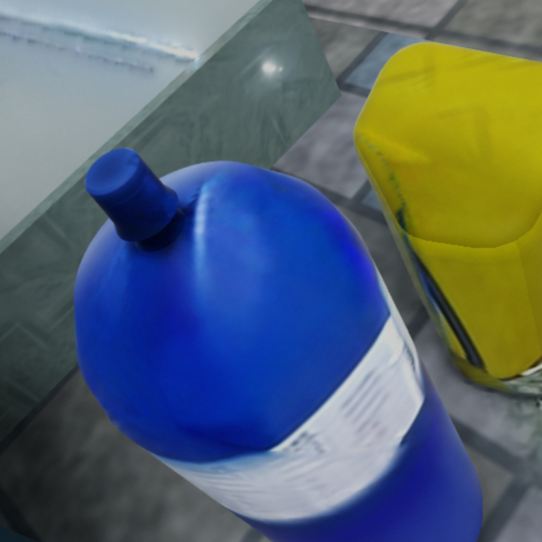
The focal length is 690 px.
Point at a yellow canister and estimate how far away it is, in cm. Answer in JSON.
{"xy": [455, 119], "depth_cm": 36.0}
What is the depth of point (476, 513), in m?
0.377
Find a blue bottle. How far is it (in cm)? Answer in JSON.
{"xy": [202, 328], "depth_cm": 20.0}
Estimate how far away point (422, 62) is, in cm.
39.7
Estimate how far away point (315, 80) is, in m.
0.646
